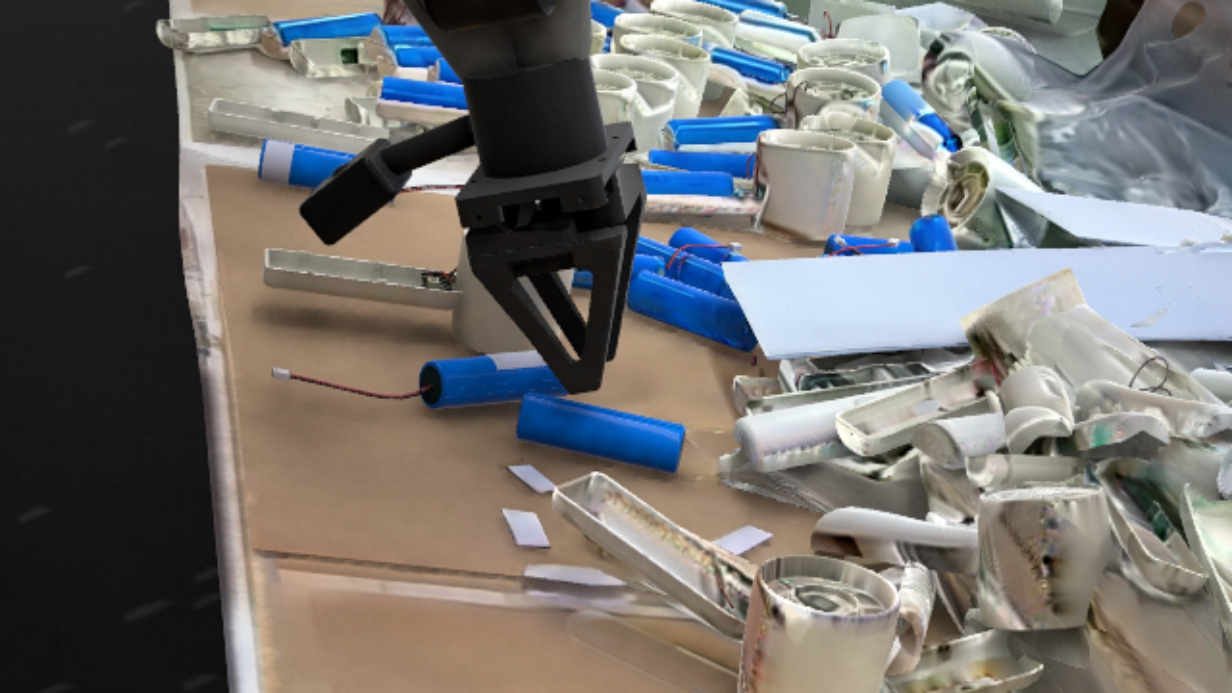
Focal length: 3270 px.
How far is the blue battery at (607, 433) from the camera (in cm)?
145.1
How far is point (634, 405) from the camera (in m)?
1.542
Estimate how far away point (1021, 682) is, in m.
1.281
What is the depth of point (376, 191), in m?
1.428
